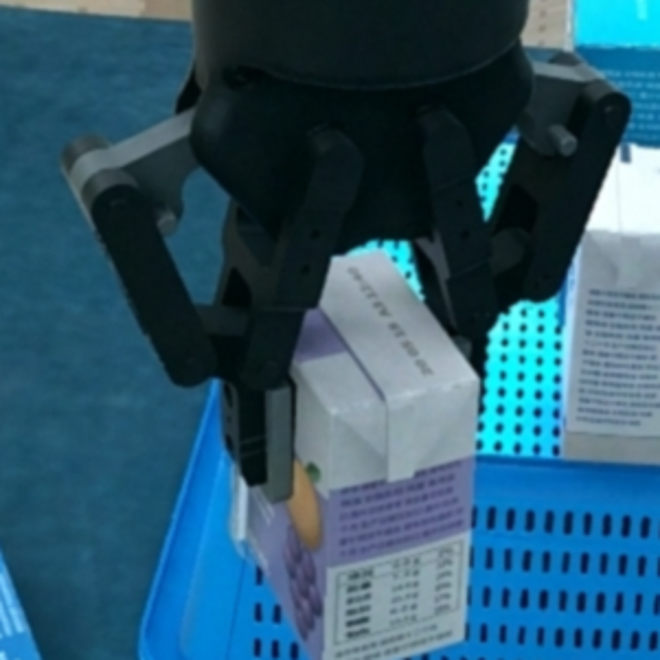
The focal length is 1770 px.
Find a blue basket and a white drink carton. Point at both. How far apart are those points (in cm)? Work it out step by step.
Blue basket: pixel (220, 597), depth ≈ 69.7 cm
White drink carton: pixel (656, 251), depth ≈ 62.8 cm
Difference in the image plane ≈ 21.6 cm
Depth difference = 69.7 − 62.8 = 6.9 cm
Total distance = √(difference in the image plane² + depth difference²) = √(21.6² + 6.9²) = 22.7 cm
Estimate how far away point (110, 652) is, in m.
0.726
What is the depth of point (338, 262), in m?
0.463
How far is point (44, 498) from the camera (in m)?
0.806
